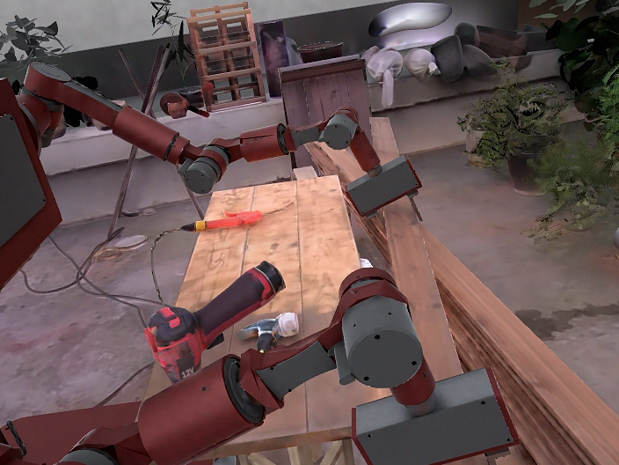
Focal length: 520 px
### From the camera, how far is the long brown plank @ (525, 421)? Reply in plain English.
Its depth is about 0.79 m.

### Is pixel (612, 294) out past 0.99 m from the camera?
Yes

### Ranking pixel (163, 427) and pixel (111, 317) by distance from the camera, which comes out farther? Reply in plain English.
Farther: pixel (111, 317)

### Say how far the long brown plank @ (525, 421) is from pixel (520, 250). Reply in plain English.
I get 1.76 m.

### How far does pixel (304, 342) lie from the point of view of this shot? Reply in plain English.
0.46 m.

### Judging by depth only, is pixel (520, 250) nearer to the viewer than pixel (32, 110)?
No

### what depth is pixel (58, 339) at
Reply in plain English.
2.29 m, roughly.

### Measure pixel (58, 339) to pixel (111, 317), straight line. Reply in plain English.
~0.23 m

